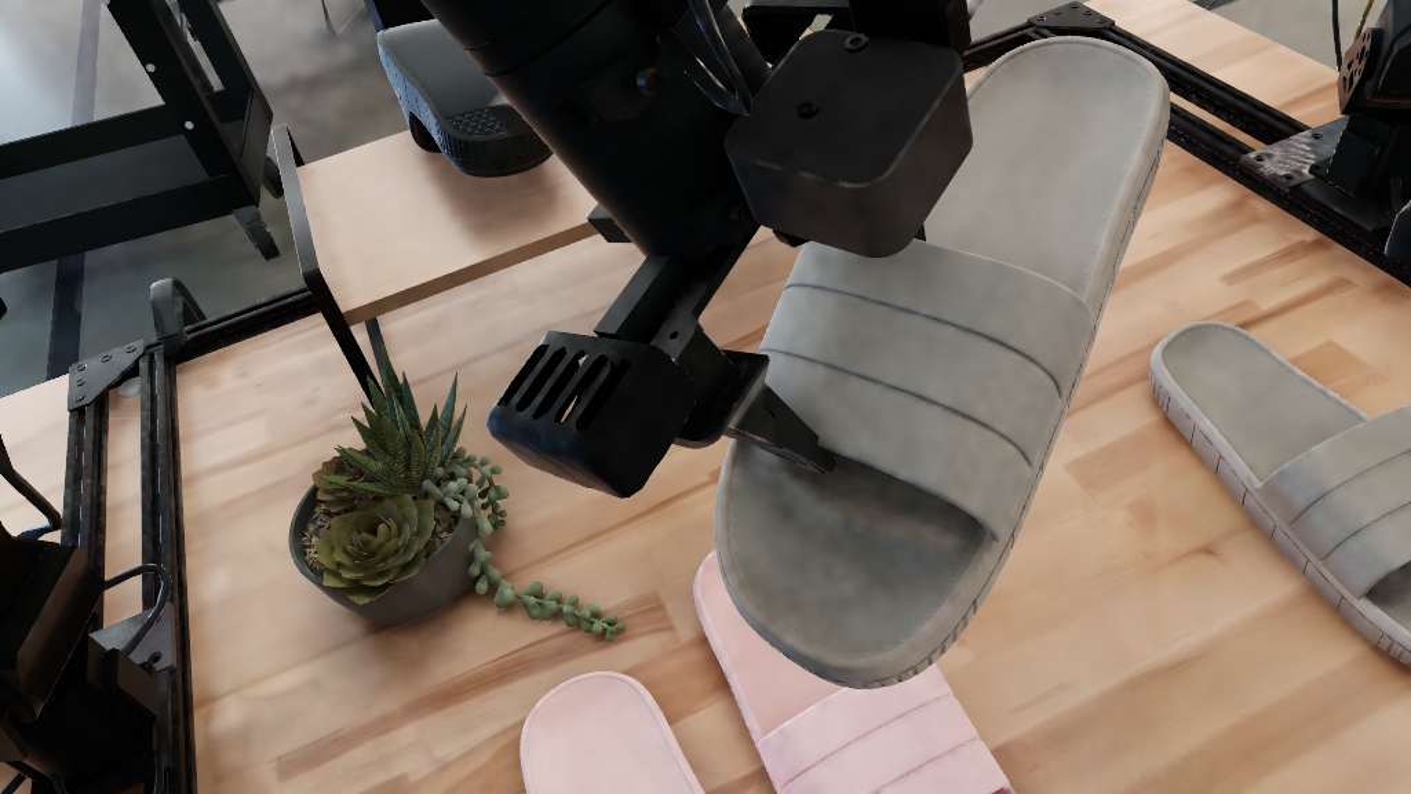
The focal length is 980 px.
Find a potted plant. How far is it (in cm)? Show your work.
Position in the image: (342, 530)
Edge pixels: (348, 610), (454, 414)
Apparent size = √((454 − 348)² + (610 − 414)²) = 223 px
Real size ≈ 13.0 cm
Depth = focal length × real size ÷ apparent size = 980 × 13.0 ÷ 223 = 57.1 cm
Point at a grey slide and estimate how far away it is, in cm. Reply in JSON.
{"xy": [1341, 487], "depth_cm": 51.1}
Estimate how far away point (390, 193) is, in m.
0.680
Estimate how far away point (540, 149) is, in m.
0.597
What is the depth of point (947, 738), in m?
0.453
